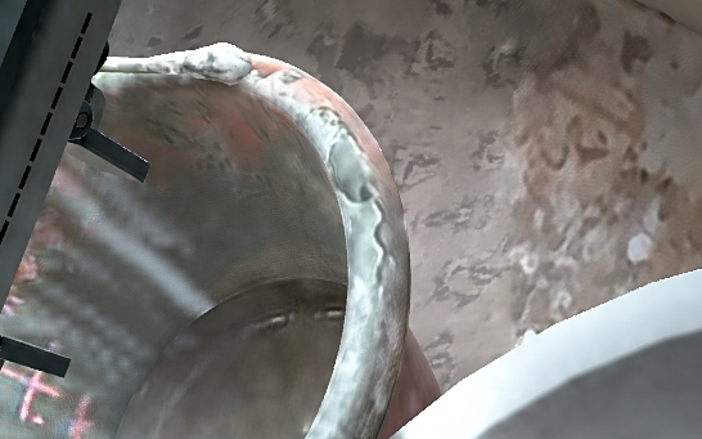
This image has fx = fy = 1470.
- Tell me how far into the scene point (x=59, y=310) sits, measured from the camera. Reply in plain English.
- Looks like 0.783 m.
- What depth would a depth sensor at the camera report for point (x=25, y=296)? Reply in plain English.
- About 0.771 m from the camera.
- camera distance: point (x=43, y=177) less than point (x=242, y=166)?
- yes
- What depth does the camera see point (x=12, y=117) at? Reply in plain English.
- Depth: 0.303 m.
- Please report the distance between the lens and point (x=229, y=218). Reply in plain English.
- 0.768 m from the camera.
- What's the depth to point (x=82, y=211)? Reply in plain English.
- Its depth is about 0.766 m.
